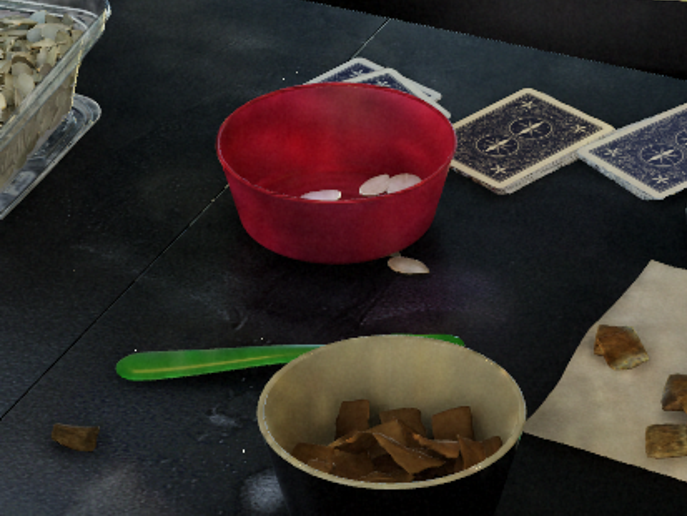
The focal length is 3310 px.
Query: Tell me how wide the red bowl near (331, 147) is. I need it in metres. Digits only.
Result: 0.1
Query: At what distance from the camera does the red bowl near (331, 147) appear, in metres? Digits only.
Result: 1.7
